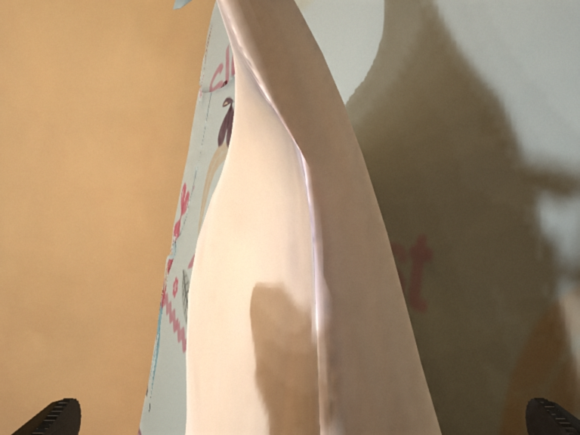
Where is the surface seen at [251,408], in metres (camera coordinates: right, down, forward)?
(-0.008, 0.042, 0.107)

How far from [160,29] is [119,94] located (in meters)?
0.164

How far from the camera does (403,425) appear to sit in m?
0.093

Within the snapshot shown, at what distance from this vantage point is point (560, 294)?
18.8cm

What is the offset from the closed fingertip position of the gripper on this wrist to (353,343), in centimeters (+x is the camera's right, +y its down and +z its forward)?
(0.9, -0.8, 0.0)

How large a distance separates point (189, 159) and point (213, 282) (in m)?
0.682

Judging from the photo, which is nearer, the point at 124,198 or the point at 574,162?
the point at 574,162

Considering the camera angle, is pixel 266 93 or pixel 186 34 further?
pixel 186 34

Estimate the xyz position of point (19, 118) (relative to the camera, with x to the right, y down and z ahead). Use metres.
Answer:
(-0.564, -0.205, 1.010)

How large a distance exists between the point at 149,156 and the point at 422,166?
37.66 inches

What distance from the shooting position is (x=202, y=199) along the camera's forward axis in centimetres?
70.4

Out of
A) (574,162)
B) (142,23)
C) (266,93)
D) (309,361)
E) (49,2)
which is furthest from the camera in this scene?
(142,23)

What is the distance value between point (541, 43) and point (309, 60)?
0.414ft

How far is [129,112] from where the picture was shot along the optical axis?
3.548ft

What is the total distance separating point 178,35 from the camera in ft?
3.480

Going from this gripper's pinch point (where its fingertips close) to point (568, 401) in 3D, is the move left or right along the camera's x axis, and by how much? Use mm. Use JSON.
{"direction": "right", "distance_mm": 102}

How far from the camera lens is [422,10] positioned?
0.288 metres

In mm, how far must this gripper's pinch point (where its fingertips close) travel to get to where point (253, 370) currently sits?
27

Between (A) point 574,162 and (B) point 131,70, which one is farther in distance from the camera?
(B) point 131,70

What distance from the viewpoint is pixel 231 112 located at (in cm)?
62.3

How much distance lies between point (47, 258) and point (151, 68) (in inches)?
19.79

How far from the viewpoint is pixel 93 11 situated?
98.8 cm

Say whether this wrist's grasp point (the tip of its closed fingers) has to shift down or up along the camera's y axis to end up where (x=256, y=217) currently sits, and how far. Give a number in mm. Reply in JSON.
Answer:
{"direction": "up", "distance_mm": 31}

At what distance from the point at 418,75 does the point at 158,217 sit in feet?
3.261

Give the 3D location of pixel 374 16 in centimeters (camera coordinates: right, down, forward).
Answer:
(5.9, -13.9, 33.6)

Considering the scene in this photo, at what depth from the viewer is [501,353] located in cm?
20.9

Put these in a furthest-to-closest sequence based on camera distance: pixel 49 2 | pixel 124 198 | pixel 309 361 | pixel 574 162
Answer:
pixel 124 198, pixel 49 2, pixel 574 162, pixel 309 361
